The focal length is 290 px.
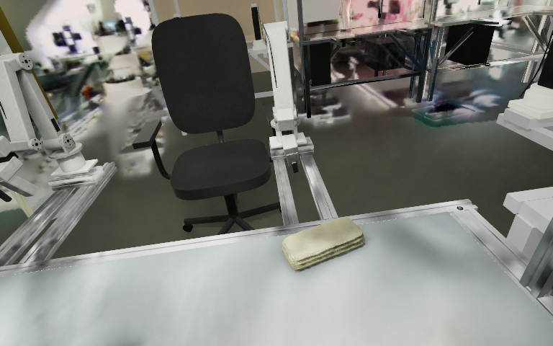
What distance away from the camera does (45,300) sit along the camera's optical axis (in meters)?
0.490

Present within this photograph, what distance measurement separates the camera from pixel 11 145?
614 mm

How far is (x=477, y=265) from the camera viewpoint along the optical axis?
17.85 inches

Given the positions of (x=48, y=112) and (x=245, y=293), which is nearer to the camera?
(x=245, y=293)

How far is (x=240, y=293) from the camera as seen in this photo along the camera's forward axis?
45.8 centimetres

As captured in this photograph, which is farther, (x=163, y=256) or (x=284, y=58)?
(x=284, y=58)

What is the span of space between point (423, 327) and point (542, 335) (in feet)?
0.447

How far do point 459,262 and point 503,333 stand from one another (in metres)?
0.114

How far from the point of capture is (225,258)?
1.721 ft

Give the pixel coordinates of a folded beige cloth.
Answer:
(334,240)

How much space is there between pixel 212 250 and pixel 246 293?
0.122 m

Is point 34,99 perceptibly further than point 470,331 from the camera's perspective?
Yes

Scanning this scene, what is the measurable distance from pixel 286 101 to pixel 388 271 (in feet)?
1.274

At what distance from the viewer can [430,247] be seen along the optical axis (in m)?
0.494

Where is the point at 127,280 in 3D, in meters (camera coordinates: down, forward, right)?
(0.186, 0.506, -0.258)

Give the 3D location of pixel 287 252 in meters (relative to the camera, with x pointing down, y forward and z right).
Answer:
(0.135, 0.496, 0.019)

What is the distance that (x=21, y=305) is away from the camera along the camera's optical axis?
0.485 metres

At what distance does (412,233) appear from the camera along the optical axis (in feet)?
1.722
